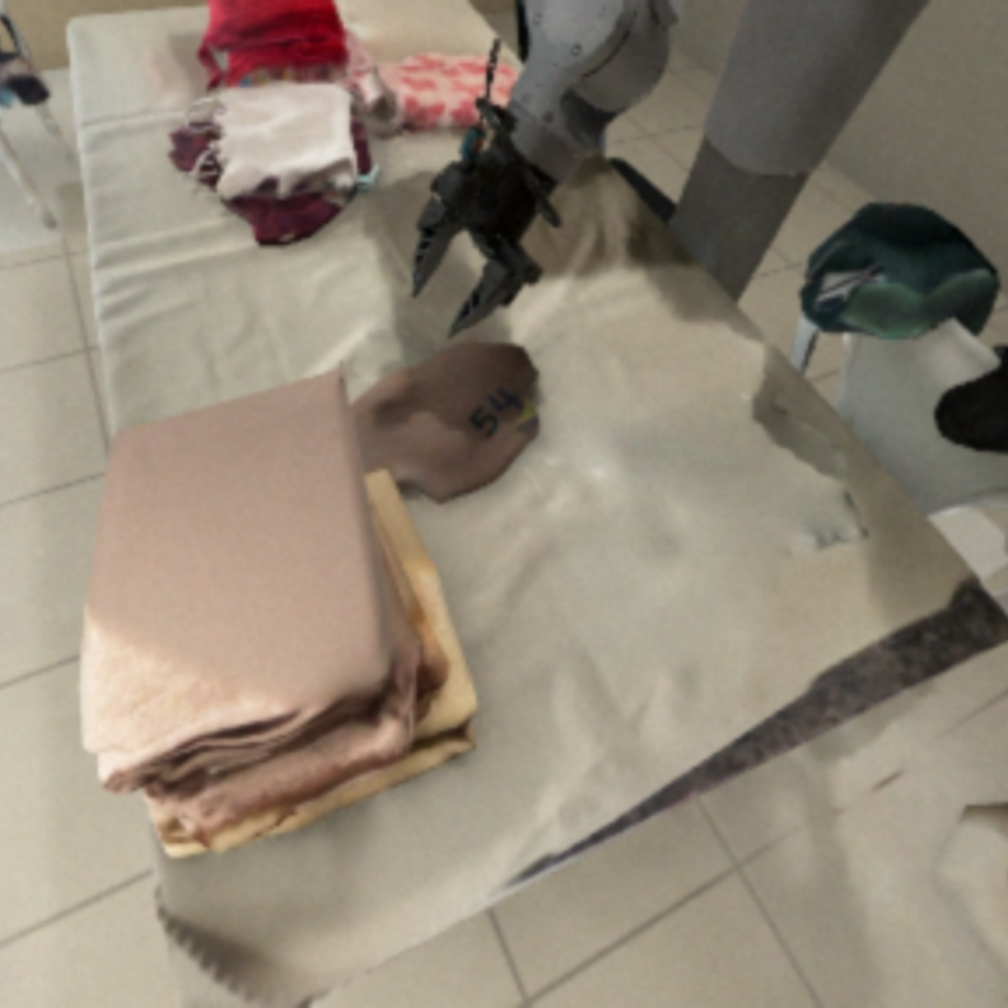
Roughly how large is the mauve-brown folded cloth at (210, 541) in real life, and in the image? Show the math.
True size: about 21.2 cm
Edge pixels: (185, 413), (255, 762)
Size in pixels = sqrt((255 - 185)^2 + (762 - 413)^2) = 356 px
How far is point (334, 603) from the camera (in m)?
0.317
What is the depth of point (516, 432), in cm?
61.6
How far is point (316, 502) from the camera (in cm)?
34.5
